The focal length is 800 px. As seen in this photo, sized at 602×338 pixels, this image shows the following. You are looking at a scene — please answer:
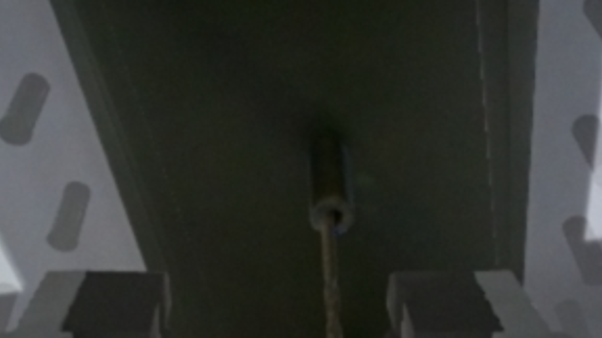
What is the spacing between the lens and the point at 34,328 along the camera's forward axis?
0.082 m

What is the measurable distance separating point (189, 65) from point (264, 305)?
54mm

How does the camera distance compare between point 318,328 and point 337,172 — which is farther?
point 318,328

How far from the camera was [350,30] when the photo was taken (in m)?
0.120

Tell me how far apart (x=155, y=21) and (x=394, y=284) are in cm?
5.3

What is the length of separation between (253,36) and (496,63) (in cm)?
3.7

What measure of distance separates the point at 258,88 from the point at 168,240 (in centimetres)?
3.6

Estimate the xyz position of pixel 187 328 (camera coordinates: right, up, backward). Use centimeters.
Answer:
(-2.3, -3.2, -15.8)

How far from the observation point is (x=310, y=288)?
0.152 metres

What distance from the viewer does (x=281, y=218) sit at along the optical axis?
141mm

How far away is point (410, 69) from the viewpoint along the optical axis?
124 millimetres

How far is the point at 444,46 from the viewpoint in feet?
0.400

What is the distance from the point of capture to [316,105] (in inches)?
5.02

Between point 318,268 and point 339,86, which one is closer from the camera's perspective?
point 339,86

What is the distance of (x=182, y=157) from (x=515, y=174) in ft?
0.184

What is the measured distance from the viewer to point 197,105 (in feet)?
0.416

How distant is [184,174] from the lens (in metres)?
0.135

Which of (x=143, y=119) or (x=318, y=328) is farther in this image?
(x=318, y=328)

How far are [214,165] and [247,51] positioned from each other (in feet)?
0.073

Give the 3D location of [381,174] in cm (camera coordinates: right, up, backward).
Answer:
(1.4, -0.1, -13.6)

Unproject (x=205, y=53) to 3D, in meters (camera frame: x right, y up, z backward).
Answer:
(-0.014, 0.018, -0.121)
